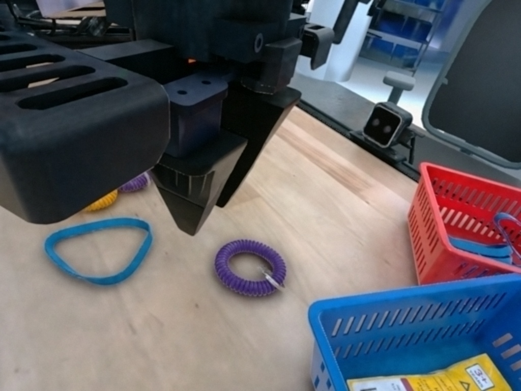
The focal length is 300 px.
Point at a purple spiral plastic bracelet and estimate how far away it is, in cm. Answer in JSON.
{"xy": [221, 268], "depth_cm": 20.4}
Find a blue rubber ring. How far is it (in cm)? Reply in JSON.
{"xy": [501, 252], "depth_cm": 24.3}
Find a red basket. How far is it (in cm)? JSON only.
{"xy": [438, 257], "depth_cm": 20.2}
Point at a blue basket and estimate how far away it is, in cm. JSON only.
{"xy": [497, 319], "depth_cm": 19.5}
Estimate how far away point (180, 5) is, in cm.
8.6
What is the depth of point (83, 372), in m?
0.153
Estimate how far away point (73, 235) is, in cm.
21.5
